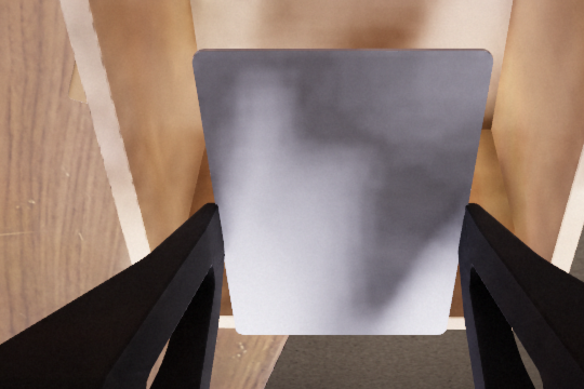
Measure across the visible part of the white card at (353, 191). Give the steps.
Real size ≈ 5.4 cm
Edges: (213, 191), (470, 191)
Size in pixels = 470 - 213 = 257 px
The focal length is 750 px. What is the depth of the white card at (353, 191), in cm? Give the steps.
Distance = focal length · real size / size in pixels = 750 · 5.4 / 257 = 15.8 cm
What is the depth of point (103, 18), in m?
0.152
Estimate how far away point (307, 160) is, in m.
0.151
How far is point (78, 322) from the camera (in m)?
0.105
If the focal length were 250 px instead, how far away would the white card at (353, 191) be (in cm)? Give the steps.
Distance = focal length · real size / size in pixels = 250 · 5.4 / 257 = 5.3 cm
